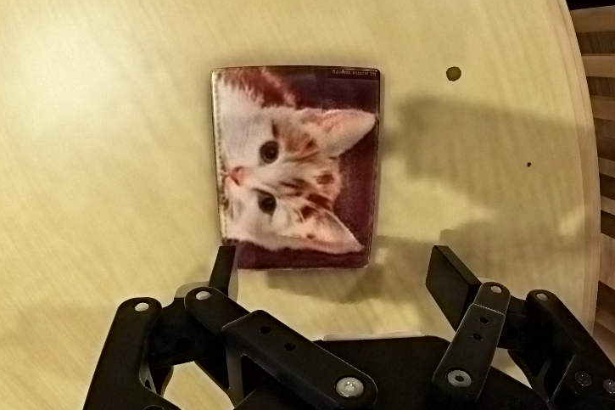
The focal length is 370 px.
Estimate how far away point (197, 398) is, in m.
0.238
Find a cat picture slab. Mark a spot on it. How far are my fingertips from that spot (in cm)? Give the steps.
Where the fingertips would meet: at (332, 251), depth ≈ 17.1 cm
Cat picture slab: at (288, 186), depth ≈ 16.8 cm
Forward = object depth − fingertip depth = 16.8 − 17.1 = -0.3 cm
Right of the fingertips ≈ -2.0 cm
Down from the fingertips ≈ -3.0 cm
Total distance = √(forward² + right² + down²) = √((-0.3)² + (-2.0)² + (-3.0)²) = 3.6 cm
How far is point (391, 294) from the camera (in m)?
0.206
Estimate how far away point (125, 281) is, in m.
0.197
